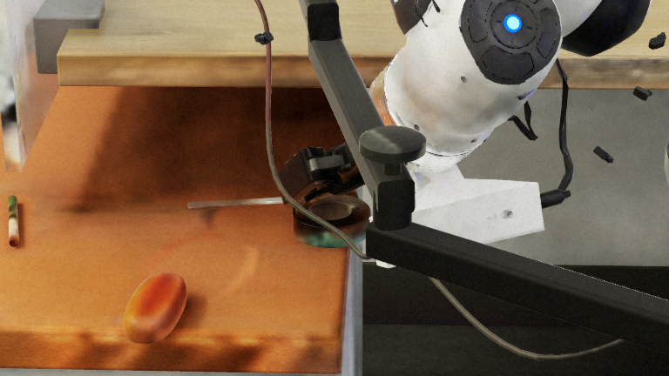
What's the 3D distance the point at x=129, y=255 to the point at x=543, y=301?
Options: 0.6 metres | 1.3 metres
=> 0.6 metres
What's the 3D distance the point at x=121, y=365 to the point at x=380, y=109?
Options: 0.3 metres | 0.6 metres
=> 0.3 metres
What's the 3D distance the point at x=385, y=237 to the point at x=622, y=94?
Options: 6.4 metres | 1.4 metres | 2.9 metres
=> 1.4 metres
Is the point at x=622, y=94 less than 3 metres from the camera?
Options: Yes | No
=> Yes
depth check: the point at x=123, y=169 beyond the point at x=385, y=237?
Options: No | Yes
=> Yes
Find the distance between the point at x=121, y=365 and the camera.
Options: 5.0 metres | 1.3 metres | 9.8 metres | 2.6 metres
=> 1.3 metres
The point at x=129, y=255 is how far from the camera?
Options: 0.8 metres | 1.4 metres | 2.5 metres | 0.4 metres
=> 1.4 metres
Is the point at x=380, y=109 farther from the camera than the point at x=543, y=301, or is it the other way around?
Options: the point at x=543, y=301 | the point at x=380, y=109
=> the point at x=380, y=109
